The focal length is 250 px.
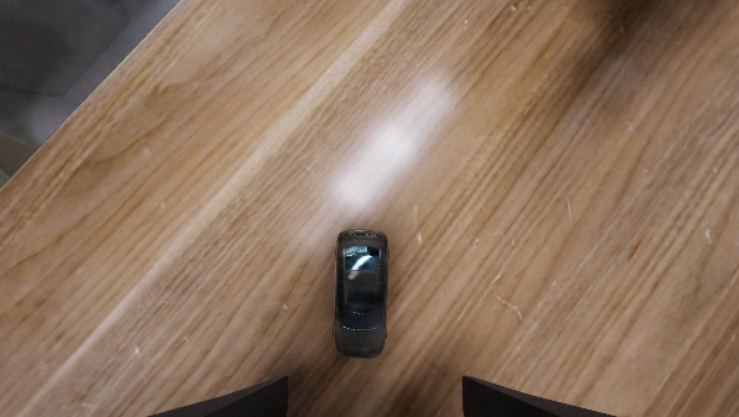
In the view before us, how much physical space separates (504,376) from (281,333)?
13.8 centimetres

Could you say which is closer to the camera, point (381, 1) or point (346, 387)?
point (346, 387)

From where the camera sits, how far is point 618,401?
148 millimetres

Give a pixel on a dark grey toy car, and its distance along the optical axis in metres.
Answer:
(361,342), 0.134 metres

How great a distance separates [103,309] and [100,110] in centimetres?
12.7

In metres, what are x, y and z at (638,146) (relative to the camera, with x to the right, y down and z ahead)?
(0.174, -0.040, 0.162)

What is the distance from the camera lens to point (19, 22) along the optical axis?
26.9cm

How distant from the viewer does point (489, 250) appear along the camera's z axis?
0.155 m

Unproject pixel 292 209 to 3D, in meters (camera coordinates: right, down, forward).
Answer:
(-0.049, 0.001, 0.156)

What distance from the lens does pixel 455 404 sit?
146mm

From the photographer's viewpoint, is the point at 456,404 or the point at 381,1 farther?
the point at 381,1

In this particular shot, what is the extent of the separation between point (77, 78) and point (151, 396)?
416 millimetres

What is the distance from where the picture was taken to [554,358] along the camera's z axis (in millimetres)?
150

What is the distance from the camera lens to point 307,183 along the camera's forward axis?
6.19 inches

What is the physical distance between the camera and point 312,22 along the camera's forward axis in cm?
16.7

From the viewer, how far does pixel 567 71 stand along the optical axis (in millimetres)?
166

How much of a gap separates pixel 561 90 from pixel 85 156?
31.1 cm

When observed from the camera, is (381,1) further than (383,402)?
Yes
